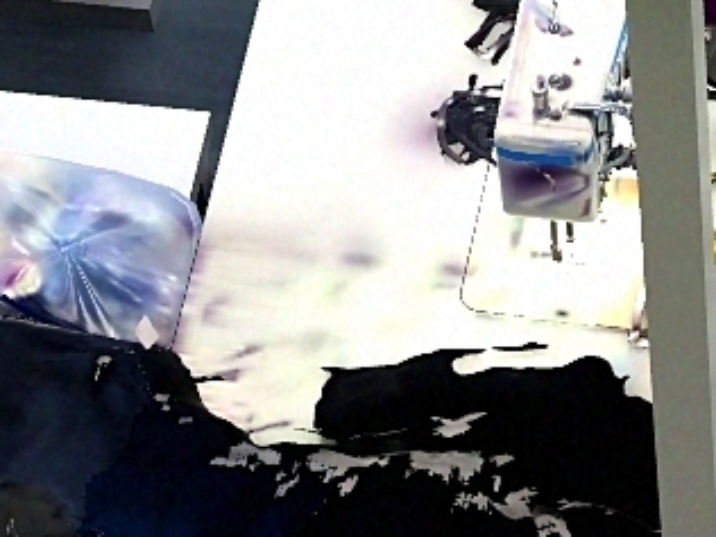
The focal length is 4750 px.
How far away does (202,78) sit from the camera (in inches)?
207.32

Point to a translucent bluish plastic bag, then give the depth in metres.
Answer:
(87, 236), 4.212 metres

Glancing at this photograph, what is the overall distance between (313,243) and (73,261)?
8.41 inches

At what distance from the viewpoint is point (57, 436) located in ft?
13.095

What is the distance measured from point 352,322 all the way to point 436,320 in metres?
0.074

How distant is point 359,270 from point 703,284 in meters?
1.183

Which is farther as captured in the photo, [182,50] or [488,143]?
[182,50]

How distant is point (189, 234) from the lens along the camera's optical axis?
13.894 ft

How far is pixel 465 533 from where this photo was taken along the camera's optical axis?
3.940 metres

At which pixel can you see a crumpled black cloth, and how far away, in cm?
(209,508), 395.0 cm

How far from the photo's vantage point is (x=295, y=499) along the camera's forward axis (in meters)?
3.988

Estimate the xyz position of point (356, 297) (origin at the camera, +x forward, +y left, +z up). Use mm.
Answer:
(4184, 1, -26)

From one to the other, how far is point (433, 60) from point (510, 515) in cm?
52.2

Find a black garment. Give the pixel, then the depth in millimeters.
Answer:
(547, 456), 4062 millimeters

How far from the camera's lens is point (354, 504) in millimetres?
3981

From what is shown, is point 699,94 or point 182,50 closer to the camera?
point 699,94

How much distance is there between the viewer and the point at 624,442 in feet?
13.330

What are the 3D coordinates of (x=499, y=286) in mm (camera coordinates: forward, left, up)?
(4177, -124, -16)

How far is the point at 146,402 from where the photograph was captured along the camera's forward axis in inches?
159.61

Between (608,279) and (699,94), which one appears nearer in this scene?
(699,94)
